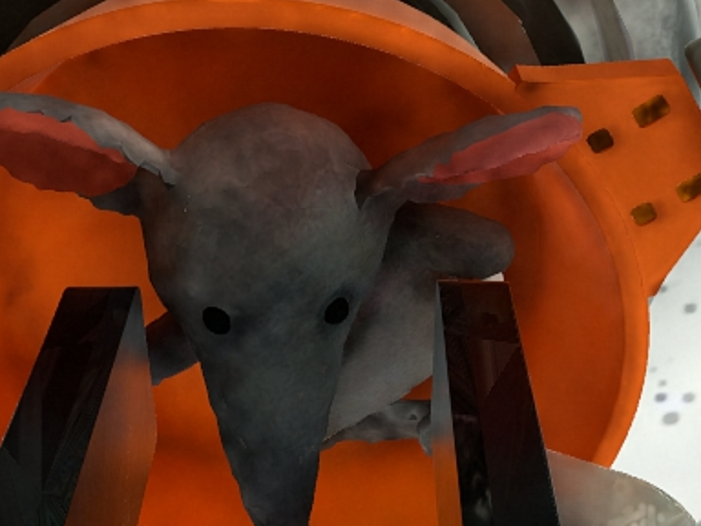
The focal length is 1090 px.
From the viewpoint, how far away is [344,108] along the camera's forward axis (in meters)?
0.134

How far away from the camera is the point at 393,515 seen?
153mm

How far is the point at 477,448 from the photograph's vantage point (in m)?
0.089

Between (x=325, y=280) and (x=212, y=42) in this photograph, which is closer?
(x=325, y=280)

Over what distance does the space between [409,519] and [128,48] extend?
74mm

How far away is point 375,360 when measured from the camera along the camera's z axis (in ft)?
0.443

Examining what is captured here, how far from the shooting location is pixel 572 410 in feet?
0.446

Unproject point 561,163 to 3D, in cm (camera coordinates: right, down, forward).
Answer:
(2.1, -1.0, 10.9)

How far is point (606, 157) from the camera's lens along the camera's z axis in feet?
0.356

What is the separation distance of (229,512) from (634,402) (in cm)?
6.3

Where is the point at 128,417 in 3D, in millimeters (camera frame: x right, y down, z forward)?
(-22, 15, 106)

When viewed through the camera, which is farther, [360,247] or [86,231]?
[86,231]

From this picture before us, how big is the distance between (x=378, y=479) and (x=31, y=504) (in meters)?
0.081

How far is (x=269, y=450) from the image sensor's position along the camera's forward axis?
110 millimetres

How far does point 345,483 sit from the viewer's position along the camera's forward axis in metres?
0.160

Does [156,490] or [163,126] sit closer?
[163,126]

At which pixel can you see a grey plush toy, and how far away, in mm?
(249, 198), 103 mm
